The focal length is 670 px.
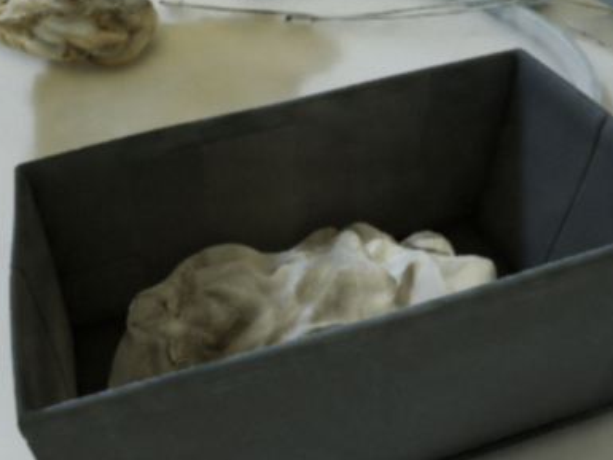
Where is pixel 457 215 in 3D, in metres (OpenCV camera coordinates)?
(0.097, -0.011, 0.464)

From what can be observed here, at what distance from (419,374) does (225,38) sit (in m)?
0.467

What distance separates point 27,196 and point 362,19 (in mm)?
445

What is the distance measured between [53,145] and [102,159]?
0.233 metres

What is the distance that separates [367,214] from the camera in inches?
16.97

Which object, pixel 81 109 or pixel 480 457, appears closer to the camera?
pixel 480 457

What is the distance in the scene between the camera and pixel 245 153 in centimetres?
36.1

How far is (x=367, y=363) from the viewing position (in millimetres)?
264

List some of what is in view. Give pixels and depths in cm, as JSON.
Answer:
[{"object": "grey box", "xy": [198, 440], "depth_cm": 25.8}, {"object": "cream clothes", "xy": [113, 29], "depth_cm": 58.8}]

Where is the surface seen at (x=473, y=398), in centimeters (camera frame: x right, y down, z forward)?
(7.1, 7.3, 31.8)

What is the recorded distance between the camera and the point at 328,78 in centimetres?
60.6

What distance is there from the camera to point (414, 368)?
11.01 inches

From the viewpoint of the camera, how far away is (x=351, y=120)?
373 mm

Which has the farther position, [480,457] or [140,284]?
[140,284]

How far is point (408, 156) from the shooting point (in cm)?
40.8

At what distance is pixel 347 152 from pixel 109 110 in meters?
0.273

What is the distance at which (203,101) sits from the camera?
0.579 m
